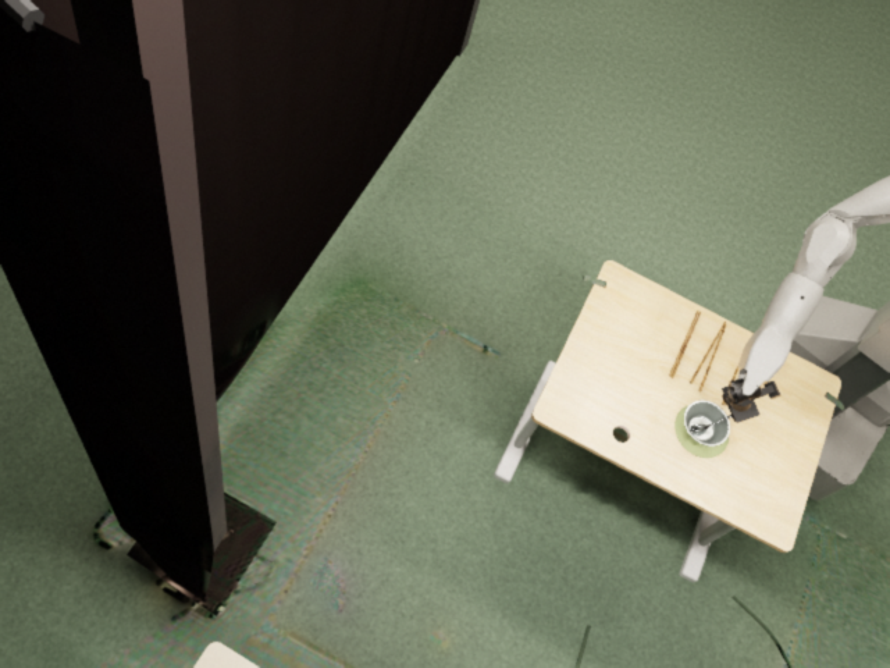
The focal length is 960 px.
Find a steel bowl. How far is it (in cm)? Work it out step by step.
Position in the image: (715, 439)
Endpoints: (689, 405), (725, 440)
Size in pixels = sqrt((725 - 689)^2 + (440 - 405)^2) = 50 px
Physical size ≈ 13.8 cm
Distance from the camera = focal length * physical size / size in pixels = 960 * 13.8 / 50 = 265.0 cm
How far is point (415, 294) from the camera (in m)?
3.509
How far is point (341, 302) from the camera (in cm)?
344.0
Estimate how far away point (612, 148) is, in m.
3.985
